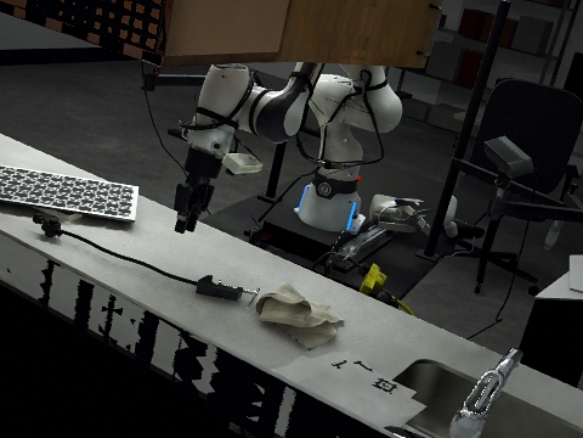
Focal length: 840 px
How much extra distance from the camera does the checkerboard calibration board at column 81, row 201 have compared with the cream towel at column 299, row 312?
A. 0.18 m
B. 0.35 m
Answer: B
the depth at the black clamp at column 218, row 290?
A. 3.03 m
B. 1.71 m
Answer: B
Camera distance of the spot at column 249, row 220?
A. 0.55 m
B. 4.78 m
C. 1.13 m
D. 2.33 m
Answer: D
